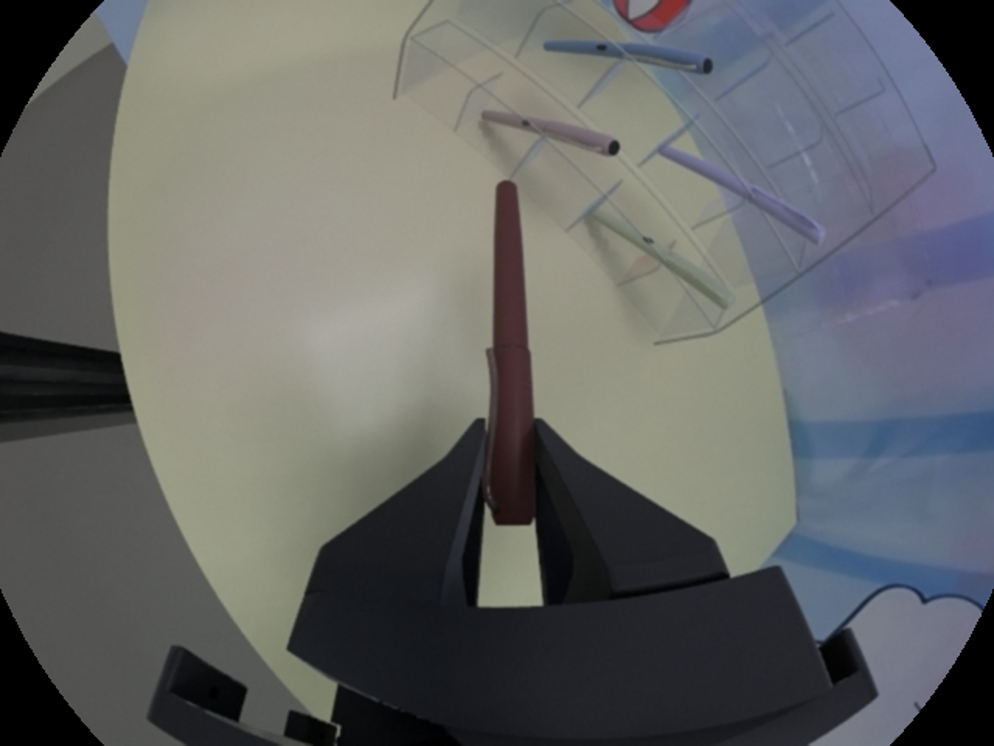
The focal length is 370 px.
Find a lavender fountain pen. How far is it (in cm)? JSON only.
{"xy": [781, 210], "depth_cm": 16.8}
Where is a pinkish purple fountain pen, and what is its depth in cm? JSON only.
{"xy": [609, 148], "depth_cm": 17.7}
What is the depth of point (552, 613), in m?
0.038
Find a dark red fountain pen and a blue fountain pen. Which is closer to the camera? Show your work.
Dark red fountain pen: at (507, 454), depth: about 10.5 cm
Blue fountain pen: at (704, 64), depth: about 12.7 cm
Comparison: 10.5 < 12.7
Closer: dark red fountain pen
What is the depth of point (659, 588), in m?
0.040
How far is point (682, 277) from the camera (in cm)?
22.6
